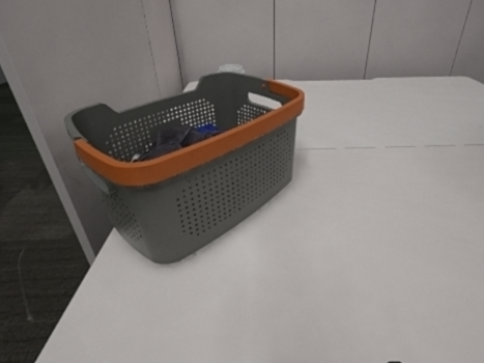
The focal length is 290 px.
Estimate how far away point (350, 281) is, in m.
0.420
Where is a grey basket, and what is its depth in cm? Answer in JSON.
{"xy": [141, 190], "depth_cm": 36.7}
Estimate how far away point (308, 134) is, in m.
0.823
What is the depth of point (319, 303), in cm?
39.2
